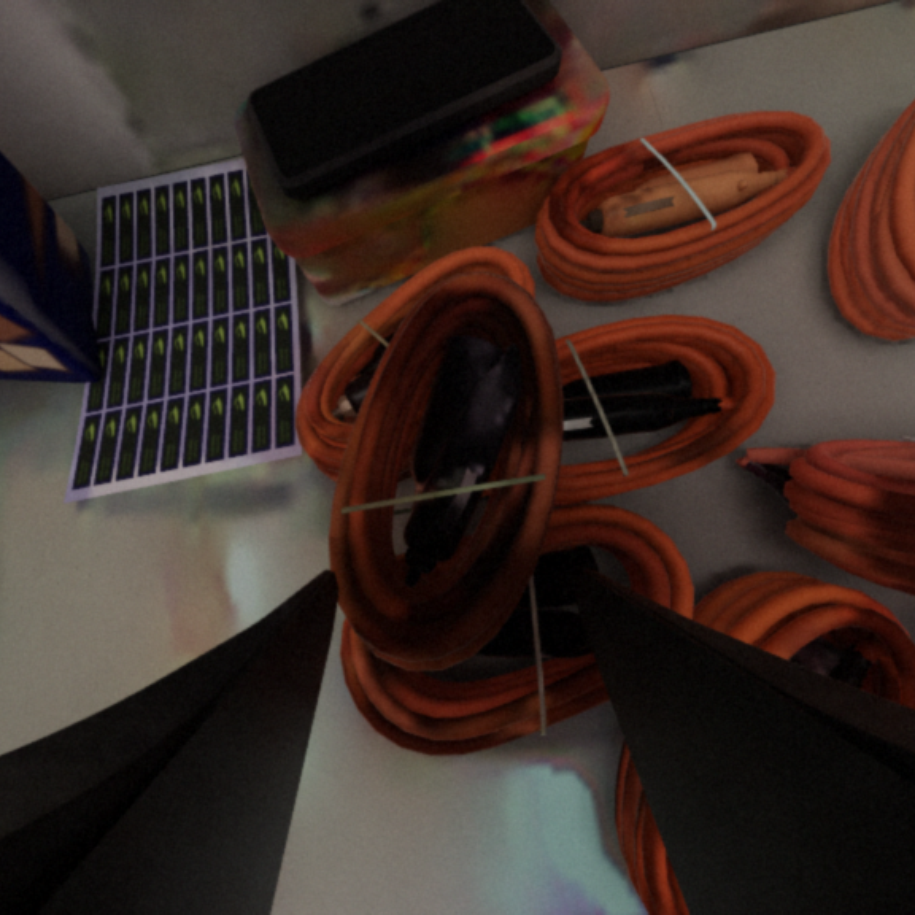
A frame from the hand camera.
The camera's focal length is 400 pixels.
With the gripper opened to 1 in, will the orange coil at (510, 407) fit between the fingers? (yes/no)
no
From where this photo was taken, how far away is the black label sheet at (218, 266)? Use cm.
about 26.4 cm
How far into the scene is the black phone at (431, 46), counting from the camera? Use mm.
about 195 mm
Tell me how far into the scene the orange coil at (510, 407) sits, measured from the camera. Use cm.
about 14.6 cm
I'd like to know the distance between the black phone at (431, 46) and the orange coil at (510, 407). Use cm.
about 19.2 cm
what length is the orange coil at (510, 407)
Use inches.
about 5.5 in
